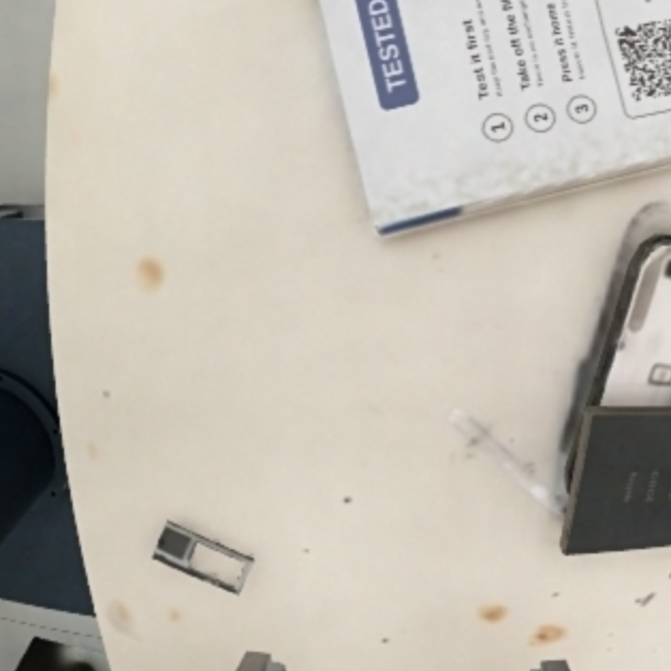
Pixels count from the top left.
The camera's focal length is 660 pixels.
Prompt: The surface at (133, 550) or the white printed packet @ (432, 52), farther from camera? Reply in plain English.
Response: Between the surface at (133, 550) and the white printed packet @ (432, 52), the one lying at greater depth is the surface at (133, 550).

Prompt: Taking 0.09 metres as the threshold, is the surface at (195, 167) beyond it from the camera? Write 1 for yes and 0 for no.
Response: 1

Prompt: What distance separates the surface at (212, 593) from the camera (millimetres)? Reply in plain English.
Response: Looking through the camera, the surface at (212, 593) is about 208 millimetres away.

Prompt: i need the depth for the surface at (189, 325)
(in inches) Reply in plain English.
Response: Looking through the camera, the surface at (189, 325) is about 7 inches away.

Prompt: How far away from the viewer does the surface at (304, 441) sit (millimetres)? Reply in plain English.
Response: In this image, the depth of the surface at (304, 441) is roughly 188 millimetres.

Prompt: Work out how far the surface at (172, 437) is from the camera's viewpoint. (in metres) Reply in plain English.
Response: The surface at (172, 437) lies at roughly 0.19 metres from the camera.

